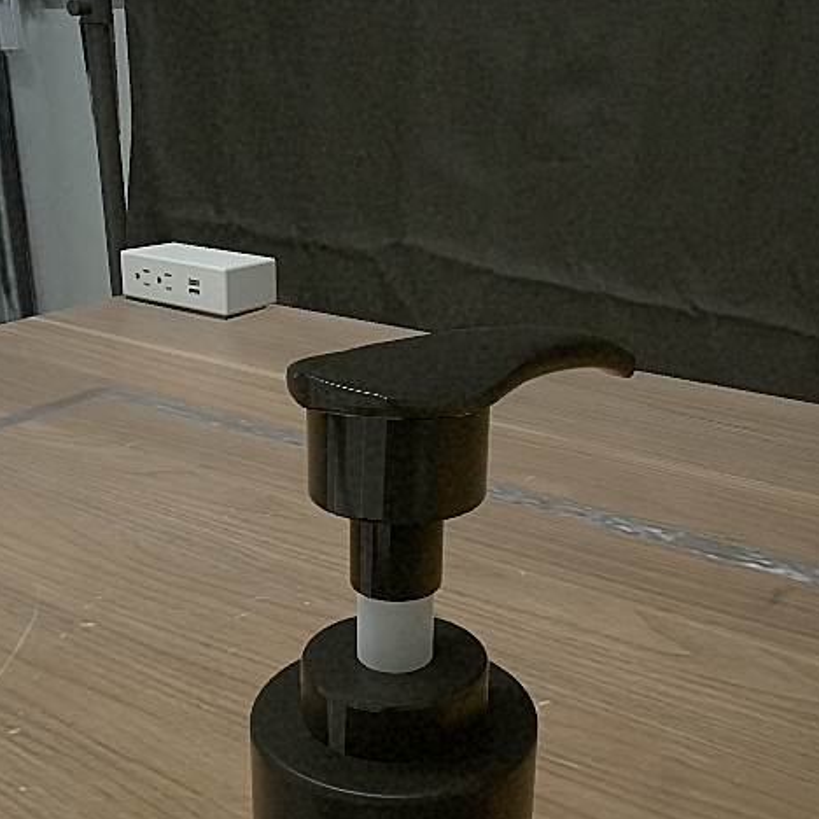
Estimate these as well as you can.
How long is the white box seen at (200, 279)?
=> Maybe 0.16 meters.
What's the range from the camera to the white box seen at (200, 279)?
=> I'd estimate 0.93 meters.
